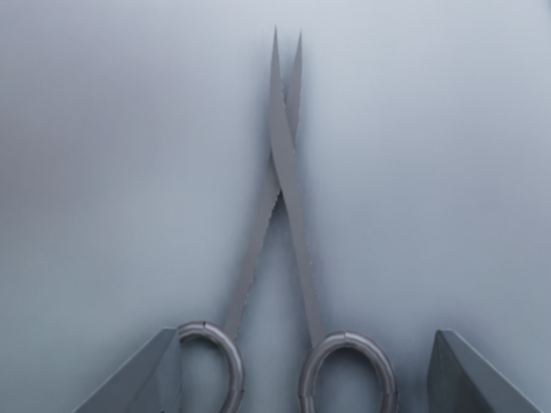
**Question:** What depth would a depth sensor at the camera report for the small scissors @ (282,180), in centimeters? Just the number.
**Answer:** 11.6

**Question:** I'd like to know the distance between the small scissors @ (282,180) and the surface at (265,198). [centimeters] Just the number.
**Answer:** 0.5

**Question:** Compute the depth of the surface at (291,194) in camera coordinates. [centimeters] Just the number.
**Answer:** 11.6

